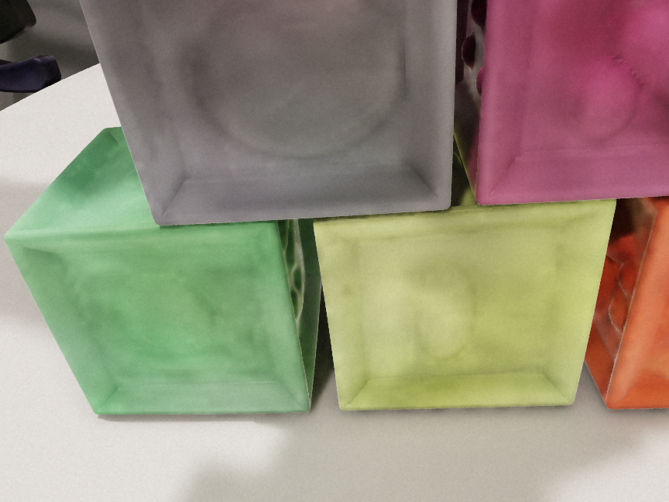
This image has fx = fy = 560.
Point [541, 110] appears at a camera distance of 9.1 cm.
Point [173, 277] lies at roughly 11.3 cm from the camera.
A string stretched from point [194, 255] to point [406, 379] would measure 5.6 cm.
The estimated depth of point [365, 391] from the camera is 12.9 cm.
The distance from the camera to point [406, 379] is 12.8 cm.
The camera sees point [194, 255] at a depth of 11.0 cm.
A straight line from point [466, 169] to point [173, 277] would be 6.2 cm long.
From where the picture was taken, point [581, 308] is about 11.1 cm away.
